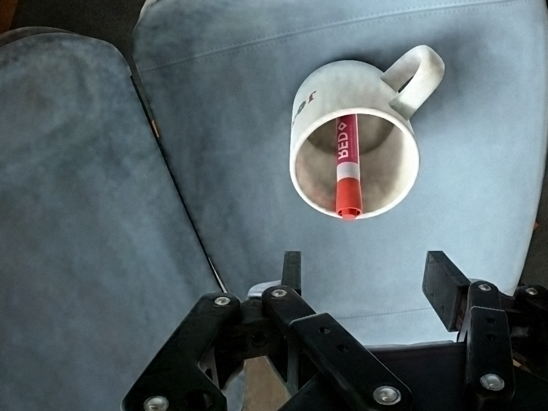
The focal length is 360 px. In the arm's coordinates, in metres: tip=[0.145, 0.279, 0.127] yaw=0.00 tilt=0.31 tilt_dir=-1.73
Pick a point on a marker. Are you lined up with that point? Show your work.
Marker: at (344, 124)
Going straight down, the gripper lands at: (348, 164)
Error right in the picture ≈ -0.002 m
Error up in the picture ≈ 0.019 m
Picture right, in the arm's axes = (cos(yaw), sin(yaw)) = (cos(0.00), sin(0.00)) = (1.000, 0.000)
Picture up, in the arm's axes = (-sin(yaw), cos(yaw)) = (0.000, 1.000)
Move = error right × picture right + error up × picture up = -0.002 × (1.000, 0.000) + 0.019 × (0.000, 1.000) = (-0.002, 0.019) m
New position = tip + move = (0.145, 0.279) + (-0.002, 0.019) = (0.143, 0.298) m
Distance to move = √((-0.002)² + 0.019²) = 0.019 m
Lined up (within 0.02 m)? 0.019 < 0.02, so yes
